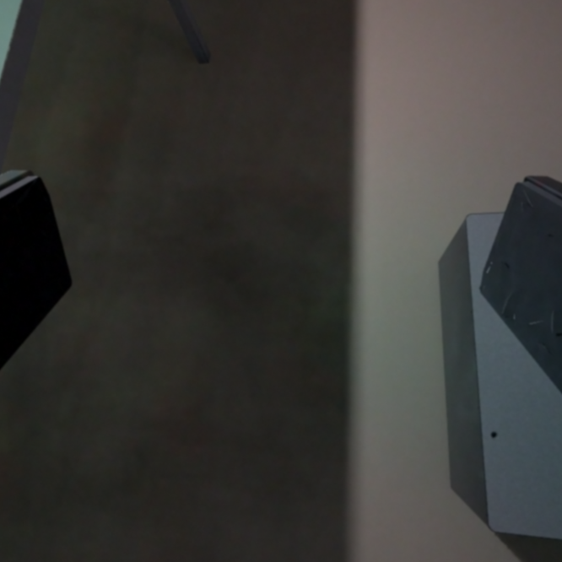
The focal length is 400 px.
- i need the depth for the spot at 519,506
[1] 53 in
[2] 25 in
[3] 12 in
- [2]
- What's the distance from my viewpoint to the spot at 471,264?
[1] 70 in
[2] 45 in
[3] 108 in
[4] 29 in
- [4]
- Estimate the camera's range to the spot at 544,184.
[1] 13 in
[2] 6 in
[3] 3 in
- [3]
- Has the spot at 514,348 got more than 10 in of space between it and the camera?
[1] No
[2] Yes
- [2]
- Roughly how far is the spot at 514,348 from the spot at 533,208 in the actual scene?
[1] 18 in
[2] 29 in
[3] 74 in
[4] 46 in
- [2]
